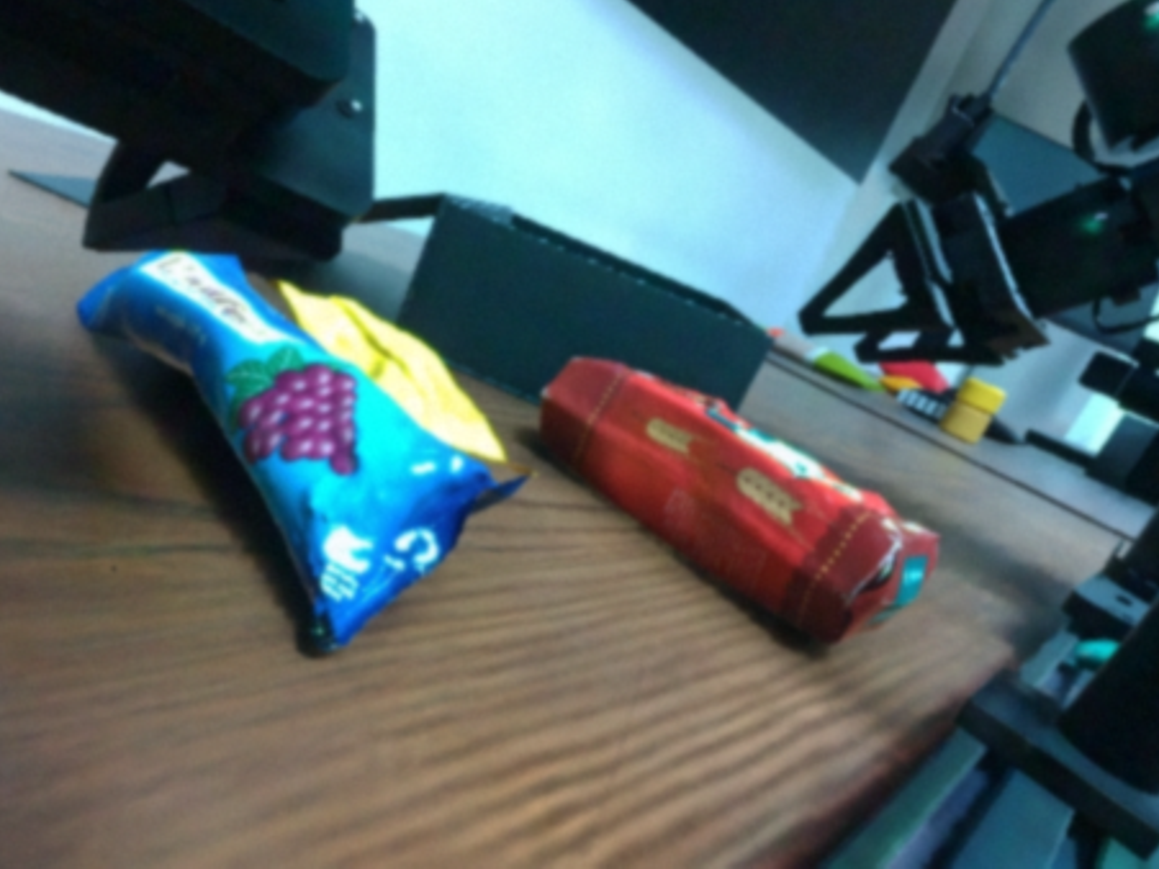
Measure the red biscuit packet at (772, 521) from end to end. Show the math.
Physical size: about 14.9 cm
Endpoints: (547, 386), (907, 602)
Apparent size = sqrt((907 - 547)^2 + (602 - 386)^2) = 420 px
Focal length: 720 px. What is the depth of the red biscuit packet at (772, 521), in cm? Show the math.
Depth = focal length * physical size / apparent size = 720 * 14.9 / 420 = 25.5 cm
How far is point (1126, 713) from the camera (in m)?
0.171
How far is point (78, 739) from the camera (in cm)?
11.2
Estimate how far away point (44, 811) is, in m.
0.100
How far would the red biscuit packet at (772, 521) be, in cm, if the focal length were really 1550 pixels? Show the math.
Depth = focal length * physical size / apparent size = 1550 * 14.9 / 420 = 55.0 cm
